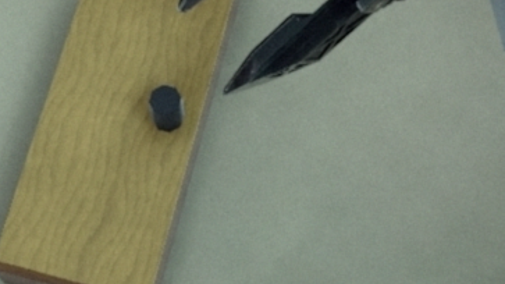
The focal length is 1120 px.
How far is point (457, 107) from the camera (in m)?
0.543
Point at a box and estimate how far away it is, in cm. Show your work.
Location: (103, 230)
Endpoints: (45, 102), (200, 145)
Apparent size = √((200 - 45)² + (145 - 102)²) = 161 px
Physical size ≈ 7.5 cm
Distance from the camera = focal length · physical size / apparent size = 1120 · 7.5 / 161 = 52.2 cm
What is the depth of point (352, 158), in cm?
53.7
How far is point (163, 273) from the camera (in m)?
0.517
